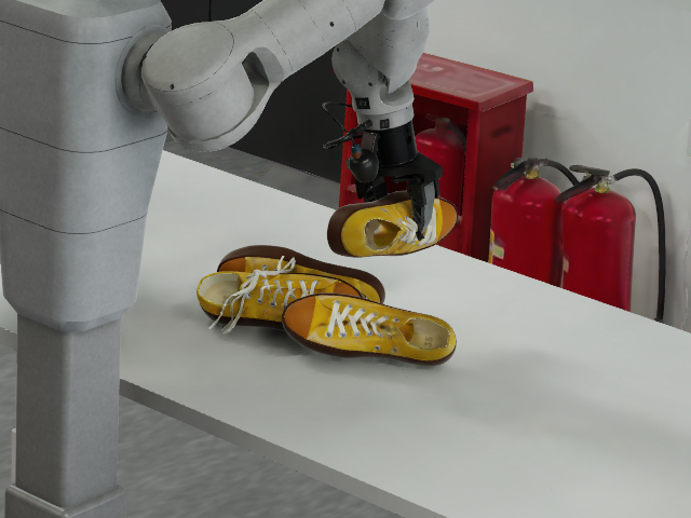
Camera distance of the yellow sneaker at 429,342, in feet? Reply in plain English.
Answer:
I'd say 11.7 feet.
Camera distance of the surface at 313,476, in feet? Reply in plain English.
Answer:
I'd say 10.8 feet.
Camera distance of the surface at 452,221, in feet? Reply in plain English.
Answer:
I'd say 12.0 feet.
